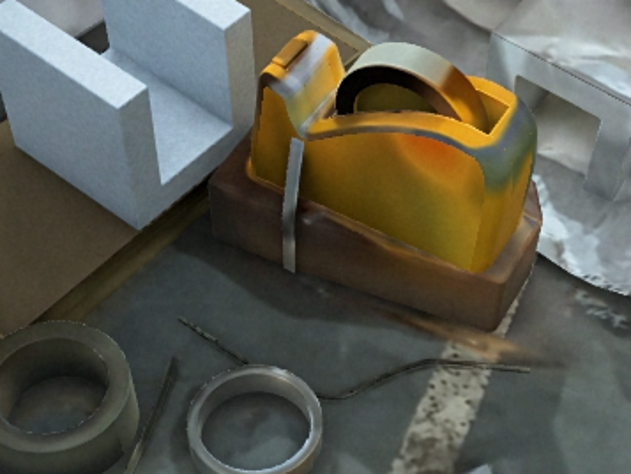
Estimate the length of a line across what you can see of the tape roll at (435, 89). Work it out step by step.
True size: about 9.0 cm
Edge pixels: (343, 76), (477, 92)
Size in pixels = sqrt((477 - 343)^2 + (92 - 76)^2) = 135 px
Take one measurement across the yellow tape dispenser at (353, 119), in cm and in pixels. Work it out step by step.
True size: about 19.6 cm
Edge pixels: (259, 77), (526, 197)
Size in pixels = sqrt((526 - 259)^2 + (197 - 77)^2) = 293 px
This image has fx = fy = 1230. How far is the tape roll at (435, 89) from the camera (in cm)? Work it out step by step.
Depth = focal length * true size / size in pixels = 1230 * 9.0 / 135 = 82.0 cm
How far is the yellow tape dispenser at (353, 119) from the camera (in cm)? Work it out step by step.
Depth = focal length * true size / size in pixels = 1230 * 19.6 / 293 = 82.3 cm
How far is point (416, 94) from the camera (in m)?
0.805
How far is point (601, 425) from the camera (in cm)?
88.9
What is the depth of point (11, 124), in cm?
90.4
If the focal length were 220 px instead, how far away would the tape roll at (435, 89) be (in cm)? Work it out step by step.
Depth = focal length * true size / size in pixels = 220 * 9.0 / 135 = 14.7 cm
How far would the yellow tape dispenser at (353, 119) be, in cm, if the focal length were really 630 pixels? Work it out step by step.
Depth = focal length * true size / size in pixels = 630 * 19.6 / 293 = 42.1 cm
